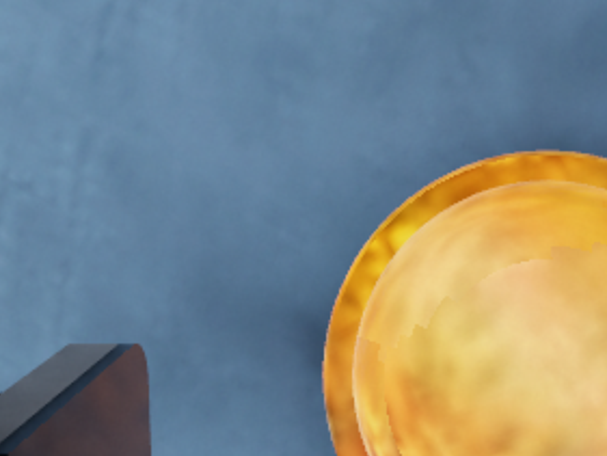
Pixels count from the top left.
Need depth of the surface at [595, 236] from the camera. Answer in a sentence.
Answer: The surface at [595, 236] sits about 127 mm away.
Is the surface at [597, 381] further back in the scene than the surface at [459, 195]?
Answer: no
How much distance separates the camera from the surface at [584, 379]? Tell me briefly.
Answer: Estimated at 121 mm.
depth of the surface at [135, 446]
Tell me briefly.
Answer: About 129 mm.
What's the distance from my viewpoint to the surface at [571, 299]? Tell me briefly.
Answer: 123 mm or so.
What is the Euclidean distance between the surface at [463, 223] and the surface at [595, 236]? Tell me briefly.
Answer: About 15 mm.
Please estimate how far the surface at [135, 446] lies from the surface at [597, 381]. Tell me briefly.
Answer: Around 47 mm, point to point.
